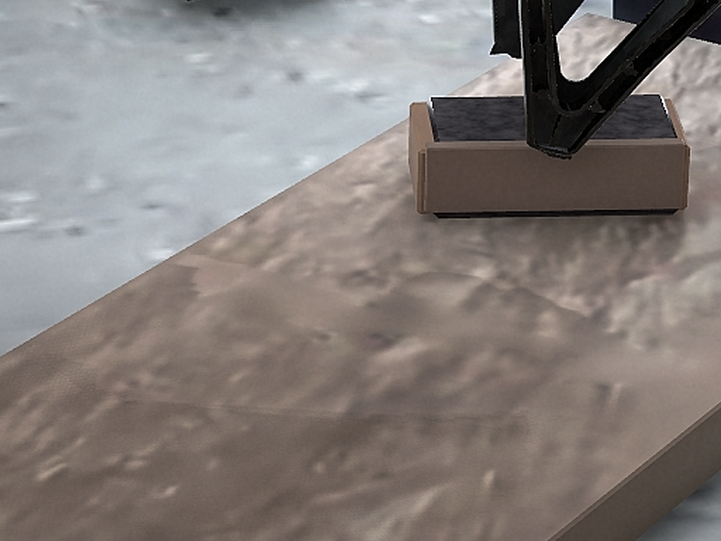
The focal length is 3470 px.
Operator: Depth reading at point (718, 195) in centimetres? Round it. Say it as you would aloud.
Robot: Ninety-seven centimetres.
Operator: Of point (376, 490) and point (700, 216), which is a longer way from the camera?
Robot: Point (700, 216).
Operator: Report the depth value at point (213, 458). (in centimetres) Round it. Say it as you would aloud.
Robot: Eighty-three centimetres.
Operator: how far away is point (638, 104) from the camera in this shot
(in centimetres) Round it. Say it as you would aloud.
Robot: Ninety-seven centimetres.
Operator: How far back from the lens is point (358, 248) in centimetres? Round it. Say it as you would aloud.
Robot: Ninety-four centimetres.
